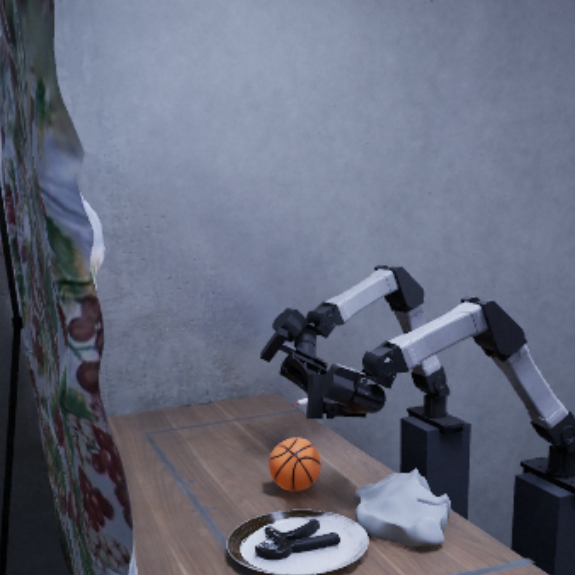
- more distant: the orange ball @ [301, 461] or the white plate @ [324, 560]: The orange ball
- the spot at pixel [324, 449] compared to the light grey cloth @ [414, 502], nearer: The light grey cloth @ [414, 502]
- the spot at pixel [201, 512] camera distance: 1.4 metres
- 3D dist the spot at pixel [324, 449] to the light grey cloth @ [414, 502]: 0.5 metres
- measured distance the white plate @ [324, 560] to the orange ball @ [301, 461]: 0.3 metres
- the spot at pixel [354, 264] camera range: 2.4 metres
